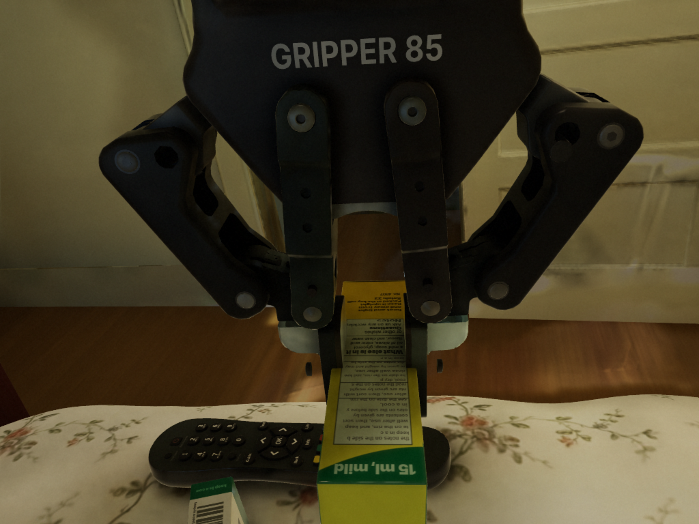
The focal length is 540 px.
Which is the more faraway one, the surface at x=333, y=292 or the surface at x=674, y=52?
surface at x=674, y=52

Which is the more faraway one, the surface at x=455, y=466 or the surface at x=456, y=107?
surface at x=455, y=466

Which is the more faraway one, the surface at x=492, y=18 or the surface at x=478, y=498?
surface at x=478, y=498

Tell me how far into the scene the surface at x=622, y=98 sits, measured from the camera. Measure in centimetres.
134.5

